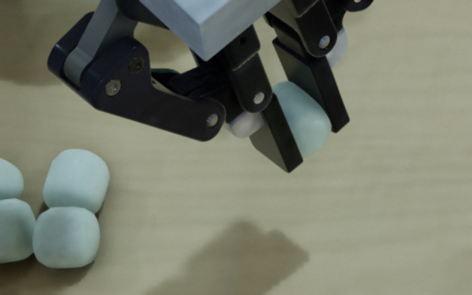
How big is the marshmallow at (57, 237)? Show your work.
Physical span ≈ 2.6 cm
Opposite edges: (32, 237), (100, 237)
Apparent span = 100 - 32 = 68 px
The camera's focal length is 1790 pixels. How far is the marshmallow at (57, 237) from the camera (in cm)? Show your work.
Depth = focal length · physical span / apparent span = 1790 · 2.6 / 68 = 68.4 cm
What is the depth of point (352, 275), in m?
0.654
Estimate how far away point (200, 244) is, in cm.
68.5
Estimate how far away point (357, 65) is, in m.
0.719
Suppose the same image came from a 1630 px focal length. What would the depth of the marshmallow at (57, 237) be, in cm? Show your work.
Depth = focal length · physical span / apparent span = 1630 · 2.6 / 68 = 62.3 cm
